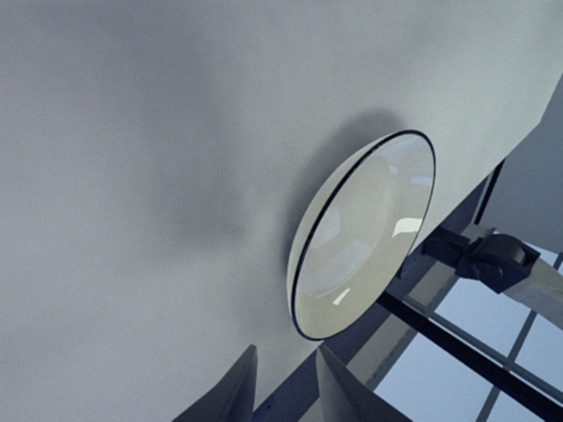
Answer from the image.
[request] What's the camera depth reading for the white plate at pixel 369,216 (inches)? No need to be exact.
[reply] approximately 9 in
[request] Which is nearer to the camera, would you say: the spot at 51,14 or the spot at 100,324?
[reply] the spot at 51,14
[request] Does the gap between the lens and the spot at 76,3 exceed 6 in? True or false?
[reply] false
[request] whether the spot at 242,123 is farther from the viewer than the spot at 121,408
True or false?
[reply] false
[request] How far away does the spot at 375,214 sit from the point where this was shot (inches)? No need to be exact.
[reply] approximately 9 in
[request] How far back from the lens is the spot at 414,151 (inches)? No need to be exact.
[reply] approximately 8 in
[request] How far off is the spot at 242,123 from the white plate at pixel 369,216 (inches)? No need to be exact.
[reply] approximately 6 in
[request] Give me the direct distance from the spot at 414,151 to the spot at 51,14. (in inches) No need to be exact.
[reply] approximately 9 in
